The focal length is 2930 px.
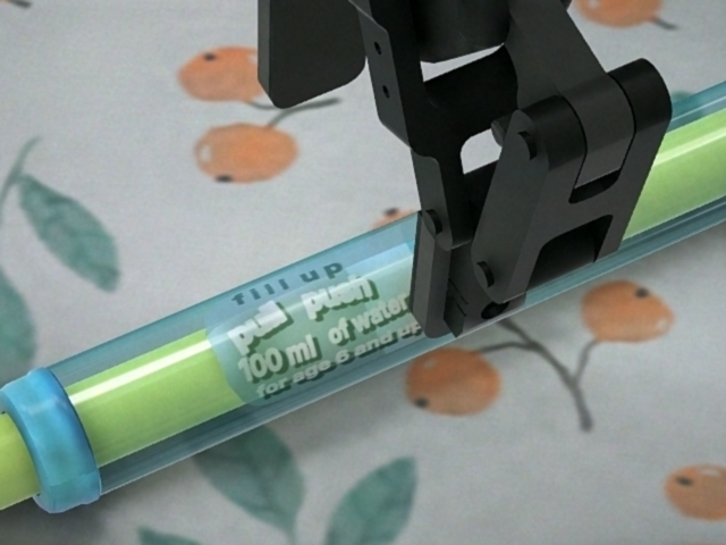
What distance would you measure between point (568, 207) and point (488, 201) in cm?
1.8

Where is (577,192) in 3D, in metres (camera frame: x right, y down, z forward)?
(0.037, -0.014, 0.501)

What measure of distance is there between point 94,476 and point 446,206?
117 mm

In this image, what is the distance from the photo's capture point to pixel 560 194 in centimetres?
49.3

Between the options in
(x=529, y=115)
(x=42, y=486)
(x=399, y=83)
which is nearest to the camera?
(x=529, y=115)

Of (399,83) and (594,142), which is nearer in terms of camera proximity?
(594,142)

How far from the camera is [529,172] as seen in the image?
48.9 centimetres

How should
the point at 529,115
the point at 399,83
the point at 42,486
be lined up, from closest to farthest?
the point at 529,115, the point at 399,83, the point at 42,486

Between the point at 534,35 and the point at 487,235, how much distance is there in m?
0.045

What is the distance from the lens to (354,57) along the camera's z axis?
60.8cm

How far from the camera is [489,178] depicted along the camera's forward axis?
0.538 metres

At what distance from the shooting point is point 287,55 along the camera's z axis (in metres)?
0.595

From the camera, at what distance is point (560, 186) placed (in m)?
0.490

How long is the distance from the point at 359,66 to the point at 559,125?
0.137 meters

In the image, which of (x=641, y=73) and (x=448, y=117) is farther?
(x=448, y=117)

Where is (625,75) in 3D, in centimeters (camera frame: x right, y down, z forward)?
(4.3, -3.3, 48.5)

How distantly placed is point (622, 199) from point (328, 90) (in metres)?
0.118

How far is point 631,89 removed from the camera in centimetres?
48.4

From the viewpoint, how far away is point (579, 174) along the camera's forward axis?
49.0 cm

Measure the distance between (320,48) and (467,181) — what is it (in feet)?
0.238

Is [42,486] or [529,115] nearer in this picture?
[529,115]

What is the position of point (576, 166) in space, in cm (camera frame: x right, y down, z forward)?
(3.5, -1.8, 48.5)

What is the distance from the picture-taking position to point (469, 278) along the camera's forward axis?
0.551m
